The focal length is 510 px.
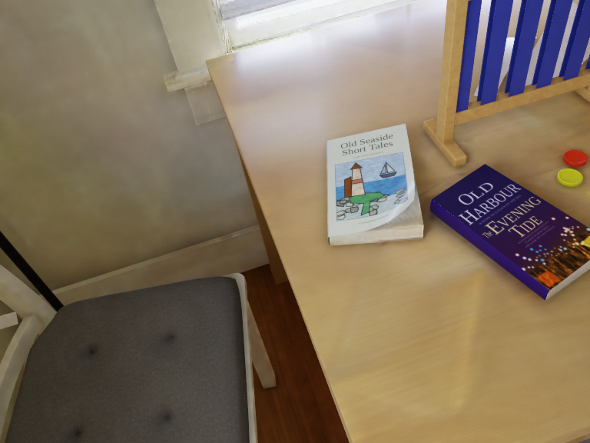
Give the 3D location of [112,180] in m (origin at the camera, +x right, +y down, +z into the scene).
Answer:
(-0.455, -0.103, 1.261)

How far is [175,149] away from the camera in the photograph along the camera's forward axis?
1.254 metres

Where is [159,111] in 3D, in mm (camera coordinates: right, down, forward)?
(-314, -256, 1171)

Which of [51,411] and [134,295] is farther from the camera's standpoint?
[134,295]

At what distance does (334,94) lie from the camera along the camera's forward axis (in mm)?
915

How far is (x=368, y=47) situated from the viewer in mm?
1013

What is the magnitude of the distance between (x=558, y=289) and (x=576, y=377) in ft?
0.341

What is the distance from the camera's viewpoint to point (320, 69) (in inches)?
38.60

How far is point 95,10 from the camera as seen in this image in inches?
38.83

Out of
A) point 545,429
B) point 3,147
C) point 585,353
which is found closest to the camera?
point 545,429

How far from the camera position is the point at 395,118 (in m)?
0.843

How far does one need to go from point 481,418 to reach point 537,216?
0.861ft

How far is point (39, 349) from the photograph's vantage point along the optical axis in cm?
94.0

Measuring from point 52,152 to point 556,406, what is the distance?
110.6cm

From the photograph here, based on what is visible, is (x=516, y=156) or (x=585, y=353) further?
(x=516, y=156)

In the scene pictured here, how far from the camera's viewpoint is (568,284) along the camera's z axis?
0.586 meters

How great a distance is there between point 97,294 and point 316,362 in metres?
0.673
